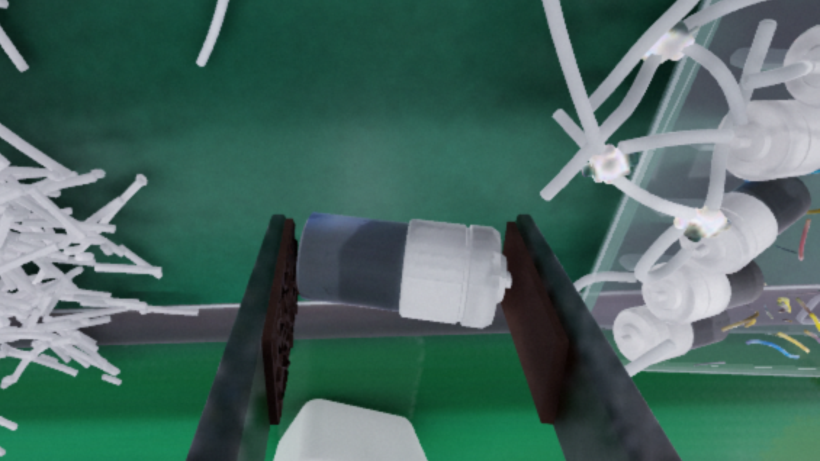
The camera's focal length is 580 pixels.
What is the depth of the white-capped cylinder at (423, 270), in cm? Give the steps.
Actual size ≈ 5.5 cm
Opposite edges: (297, 256), (510, 280)
Size in pixels = √((510 - 297)² + (280 - 256)²) = 214 px
Depth = focal length × actual size / size in pixels = 580 × 5.5 / 214 = 14.9 cm
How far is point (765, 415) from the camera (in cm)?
41.1
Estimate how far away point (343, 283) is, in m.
0.150
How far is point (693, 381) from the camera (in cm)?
38.3
